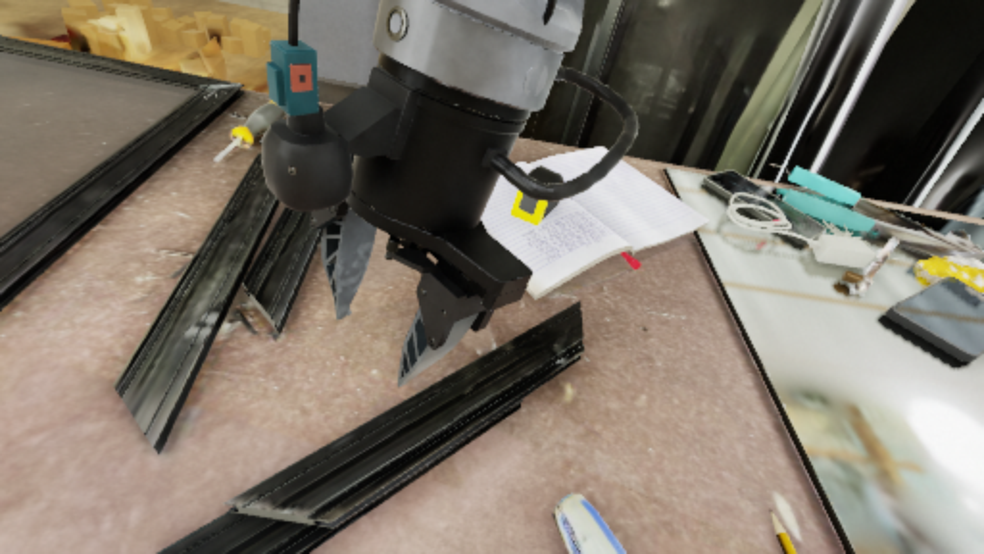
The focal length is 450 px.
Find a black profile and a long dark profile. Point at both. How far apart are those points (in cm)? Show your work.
Black profile: pixel (541, 356), depth: about 37.0 cm
Long dark profile: pixel (183, 327), depth: about 34.7 cm
Gap across the image: about 28.1 cm
Depth gap = 37.0 - 34.7 = 2.3 cm
Distance = sqrt(gap across the image^2 + depth gap^2) = sqrt(28.1^2 + 2.3^2) = 28.2 cm
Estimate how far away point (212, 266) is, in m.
0.398
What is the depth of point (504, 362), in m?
0.360
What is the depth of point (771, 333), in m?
0.470
